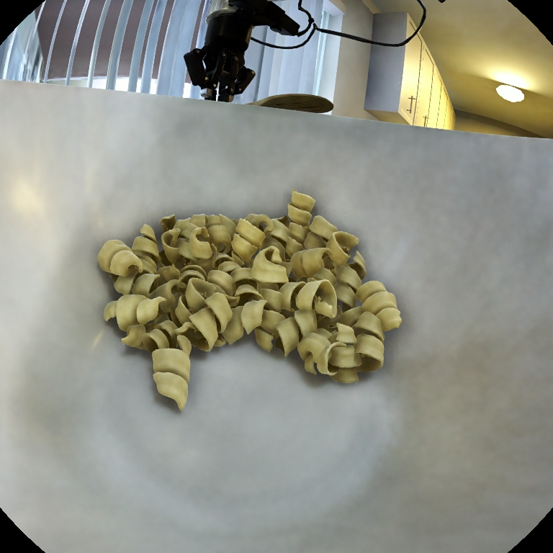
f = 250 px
Tell me how far into the scene the dry pasta seen at (302, 302) sits, measured from the camera. (Unit: centimeters) Say it as you would aloud.
=> fourteen centimetres
Please determine whether the point at (290, 423) is closer to the camera than the point at (278, 466).
=> no
Estimate the extra distance from the camera to the point at (229, 123) compared with the point at (28, 160). (Unit: centimeters) Say it as you would aloud.
=> eleven centimetres
need distance the point at (278, 466) to the point at (28, 160)
(Unit: centimeters) Say it as you would aloud.
=> nineteen centimetres
Does the point at (181, 494) or the point at (386, 39) sit farther from the camera?
=> the point at (386, 39)
From the camera, how far is the point at (124, 467)? (Unit: centimeters) Say it as you would aloud.
=> six centimetres
